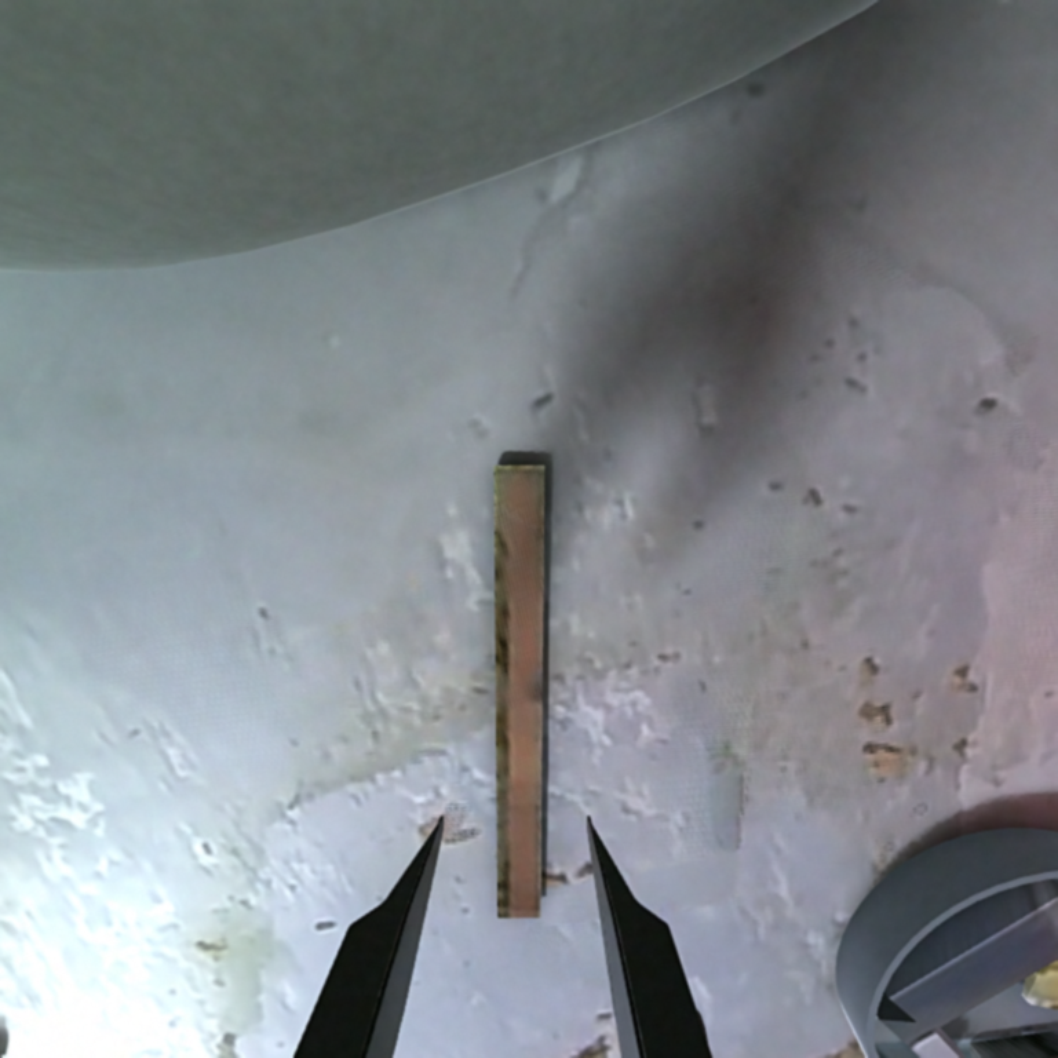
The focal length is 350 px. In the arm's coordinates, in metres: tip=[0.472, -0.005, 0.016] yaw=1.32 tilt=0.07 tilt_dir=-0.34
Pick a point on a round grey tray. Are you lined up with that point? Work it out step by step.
Round grey tray: at (864, 963)
Going straight down, the gripper lands at: (520, 704)
Offset right in the picture ≈ 0.176 m
Offset up in the picture ≈ -0.141 m
Picture right, in the arm's axes = (cos(yaw), sin(yaw)) = (cos(1.32), sin(1.32)) = (0.248, 0.969)
Picture up, in the arm's axes = (-sin(yaw), cos(yaw)) = (-0.969, 0.248)
Move = offset right × picture right + offset up × picture up = 0.176 × (0.248, 0.969) + (-0.141) × (-0.969, 0.248) = (0.180, 0.136) m
Goal = tip + move = (0.472, -0.005) + (0.180, 0.136) = (0.652, 0.131) m
Distance to move = √(0.180² + 0.136²) = 0.226 m
Lined up (within 0.02 m)? 0.226 ≥ 0.02, so no
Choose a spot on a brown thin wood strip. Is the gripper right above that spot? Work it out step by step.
Brown thin wood strip: at (525, 565)
Going straight down, the gripper lands at: (520, 704)
Offset right in the picture ≈ 0.003 m
Offset up in the picture ≈ 0.069 m
Picture right, in the arm's axes = (cos(yaw), sin(yaw)) = (cos(1.32), sin(1.32)) = (0.248, 0.969)
Picture up, in the arm's axes = (-sin(yaw), cos(yaw)) = (-0.969, 0.248)
Move = offset right × picture right + offset up × picture up = 0.003 × (0.248, 0.969) + 0.069 × (-0.969, 0.248) = (-0.066, 0.020) m
Goal = tip + move = (0.472, -0.005) + (-0.066, 0.020) = (0.406, 0.015) m
Distance to move = √((-0.066)² + 0.020²) = 0.069 m
Lined up (within 0.02 m)? 0.069 ≥ 0.02, so no
